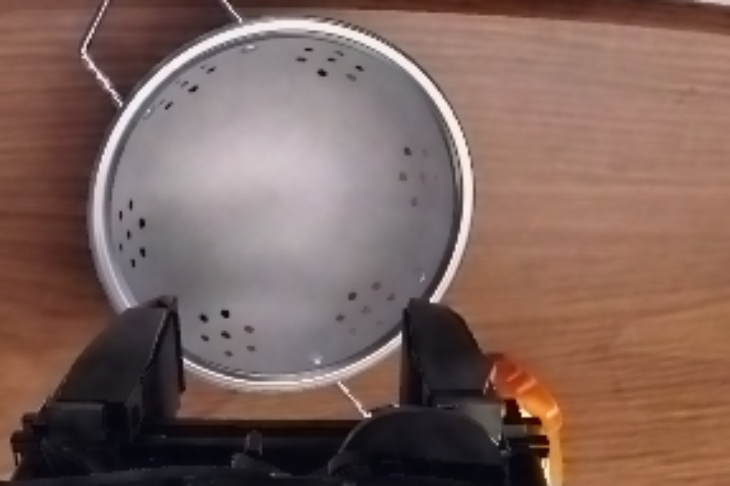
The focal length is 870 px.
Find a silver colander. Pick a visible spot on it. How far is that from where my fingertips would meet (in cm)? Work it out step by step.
Where the fingertips would meet: pixel (290, 349), depth ≈ 19.8 cm
Silver colander: pixel (316, 220), depth ≈ 24.5 cm
Forward = object depth − fingertip depth = 24.5 − 19.8 = 4.7 cm
Right of the fingertips ≈ 0.5 cm
Down from the fingertips ≈ -3.1 cm
Distance = √(forward² + right² + down²) = √(4.7² + 0.5² + (-3.1)²) = 5.7 cm
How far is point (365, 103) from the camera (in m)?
0.228
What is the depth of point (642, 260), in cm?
28.9
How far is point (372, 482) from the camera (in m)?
0.136
